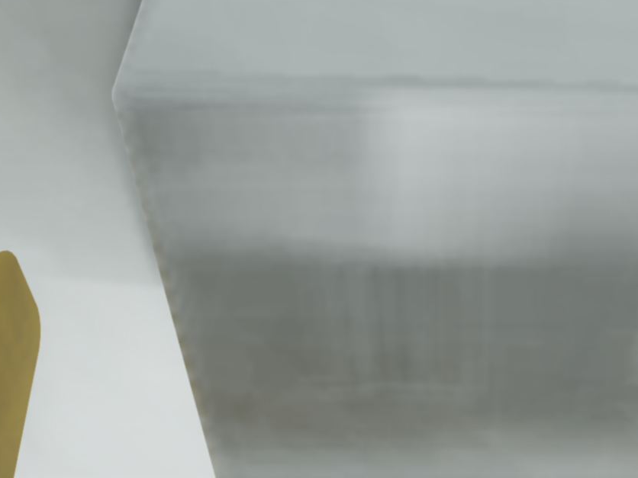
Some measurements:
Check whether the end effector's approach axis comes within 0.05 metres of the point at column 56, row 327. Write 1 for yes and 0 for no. 0
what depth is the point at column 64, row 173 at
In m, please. 0.136 metres
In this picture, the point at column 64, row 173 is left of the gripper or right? Left
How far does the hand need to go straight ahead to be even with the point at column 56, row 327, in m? 0.024 metres
